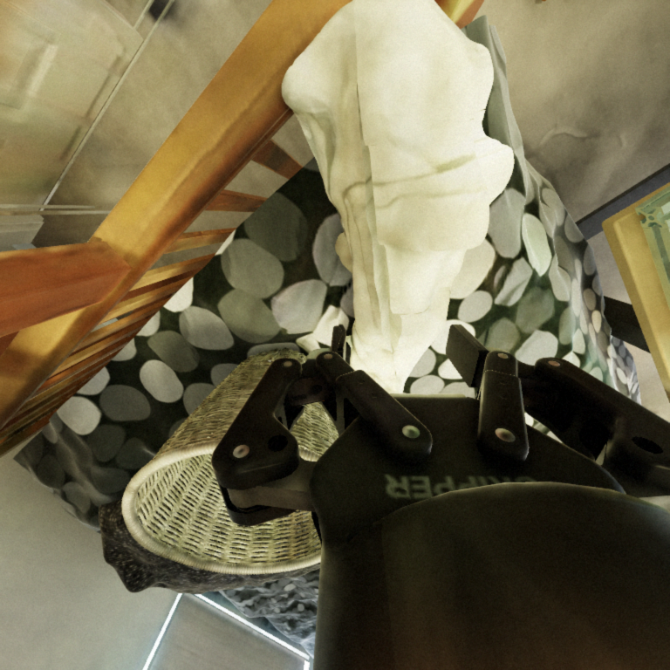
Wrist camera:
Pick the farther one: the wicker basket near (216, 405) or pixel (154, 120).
Looks like pixel (154, 120).
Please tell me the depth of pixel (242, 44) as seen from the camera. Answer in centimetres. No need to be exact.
It's about 22 centimetres away.
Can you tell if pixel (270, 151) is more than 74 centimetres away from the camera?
Nope.
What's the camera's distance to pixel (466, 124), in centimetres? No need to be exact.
About 19 centimetres from the camera.
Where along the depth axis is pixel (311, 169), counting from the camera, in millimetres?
334 millimetres, roughly.
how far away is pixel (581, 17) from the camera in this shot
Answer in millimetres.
813 millimetres, roughly.
